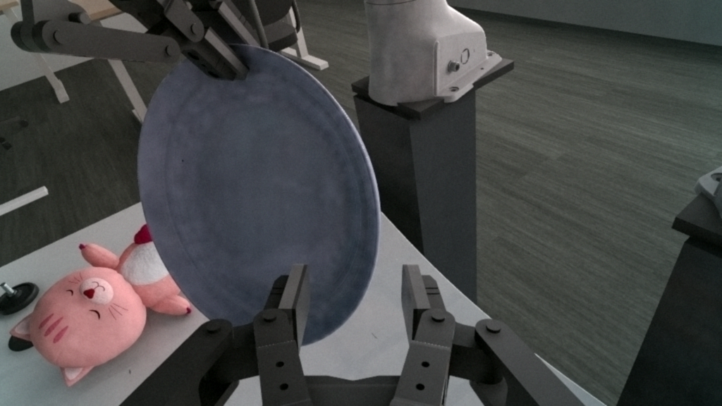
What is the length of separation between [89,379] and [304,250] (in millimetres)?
400

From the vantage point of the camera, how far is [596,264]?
53.17 inches

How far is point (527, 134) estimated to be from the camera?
1.97 metres

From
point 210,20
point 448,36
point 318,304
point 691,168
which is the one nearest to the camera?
point 210,20

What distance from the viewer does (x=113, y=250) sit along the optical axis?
0.69 meters

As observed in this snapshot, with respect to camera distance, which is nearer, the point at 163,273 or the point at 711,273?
the point at 711,273

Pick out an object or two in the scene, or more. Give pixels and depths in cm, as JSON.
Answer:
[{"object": "pink plush toy", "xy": [110, 313], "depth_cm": 48.3}]

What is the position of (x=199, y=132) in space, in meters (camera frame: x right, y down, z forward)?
(-0.114, -0.050, 0.303)

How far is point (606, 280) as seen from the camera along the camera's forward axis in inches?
51.22

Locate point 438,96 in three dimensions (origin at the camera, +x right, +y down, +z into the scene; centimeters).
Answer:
(11.3, -15.5, 62.3)

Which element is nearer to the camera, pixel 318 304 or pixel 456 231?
pixel 318 304

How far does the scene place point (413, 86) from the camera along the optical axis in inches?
24.48

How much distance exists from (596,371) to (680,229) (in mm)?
885

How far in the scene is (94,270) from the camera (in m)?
0.51

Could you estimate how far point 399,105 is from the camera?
637 millimetres

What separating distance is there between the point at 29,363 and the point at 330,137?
549 mm

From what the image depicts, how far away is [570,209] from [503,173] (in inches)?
12.51

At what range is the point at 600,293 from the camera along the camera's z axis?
49.96 inches
